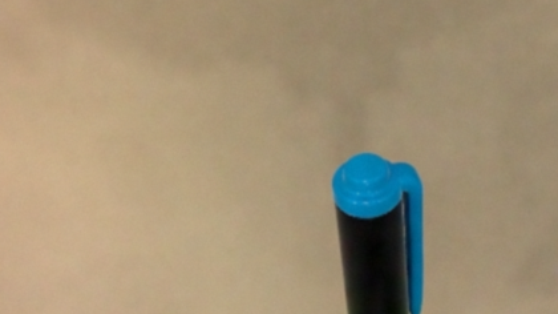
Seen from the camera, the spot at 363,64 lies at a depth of two hundred thirty millimetres.
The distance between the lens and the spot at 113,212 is two hundred sixty-three millimetres.
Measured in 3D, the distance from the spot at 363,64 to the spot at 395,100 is fifteen millimetres.
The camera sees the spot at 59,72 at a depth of two hundred thirty-two millimetres.
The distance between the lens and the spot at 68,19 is two hundred twenty-two millimetres.
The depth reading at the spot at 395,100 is two hundred thirty-seven millimetres.
